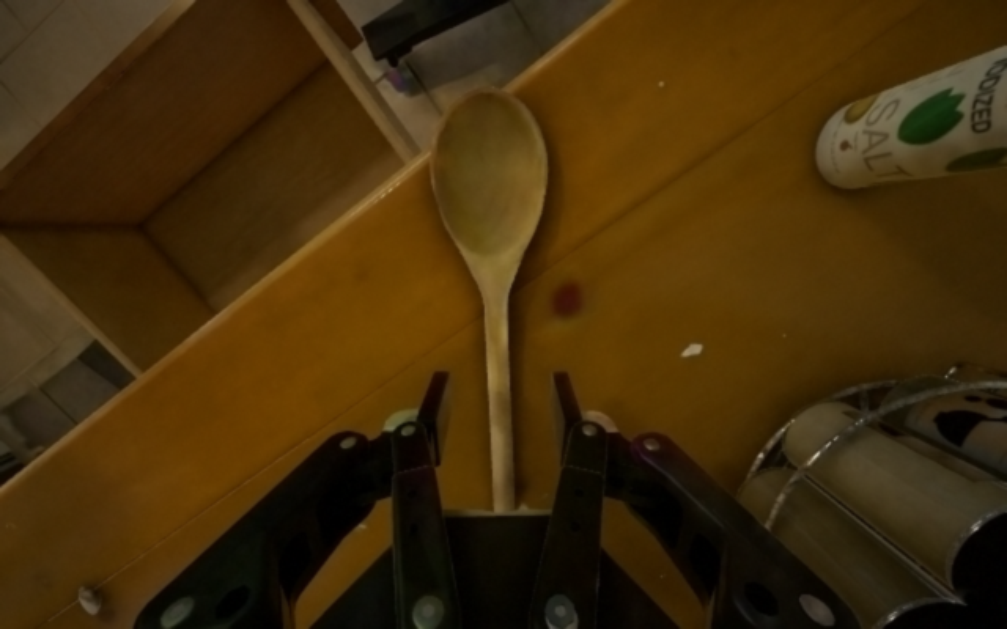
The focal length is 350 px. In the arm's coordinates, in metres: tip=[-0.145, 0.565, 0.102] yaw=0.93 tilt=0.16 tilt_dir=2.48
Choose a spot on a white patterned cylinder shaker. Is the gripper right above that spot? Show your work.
White patterned cylinder shaker: at (924, 143)
Going straight down, the gripper lands at: (500, 366)
Gap right in the image ~ 0.160 m
Gap up in the image ~ 0.100 m
Image right, in the arm's axes = (cos(yaw), sin(yaw)) = (cos(0.93), sin(0.93)) = (0.598, 0.802)
Image up, in the arm's axes = (-sin(yaw), cos(yaw)) = (-0.802, 0.598)
Move = gap right * image right + gap up * image up = 0.160 * (0.598, 0.802) + 0.100 * (-0.802, 0.598) = (0.015, 0.188) m
Goal = tip + move = (-0.145, 0.565) + (0.015, 0.188) = (-0.130, 0.753) m
Distance to move = sqrt(0.015**2 + 0.188**2) = 0.189 m
Lined up (within 0.02 m)? 0.189 >= 0.02, so no
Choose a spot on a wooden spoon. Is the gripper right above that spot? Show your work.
Wooden spoon: at (491, 125)
Going straight down, the gripper lands at: (500, 366)
Gap right in the image ~ -0.003 m
Gap up in the image ~ 0.118 m
Image right, in the arm's axes = (cos(yaw), sin(yaw)) = (cos(0.93), sin(0.93)) = (0.598, 0.802)
Image up, in the arm's axes = (-sin(yaw), cos(yaw)) = (-0.802, 0.598)
Move = gap right * image right + gap up * image up = -0.003 * (0.598, 0.802) + 0.118 * (-0.802, 0.598) = (-0.096, 0.068) m
Goal = tip + move = (-0.145, 0.565) + (-0.096, 0.068) = (-0.241, 0.633) m
Distance to move = sqrt((-0.096)**2 + 0.068**2) = 0.118 m
Lined up (within 0.02 m)? 0.118 >= 0.02, so no
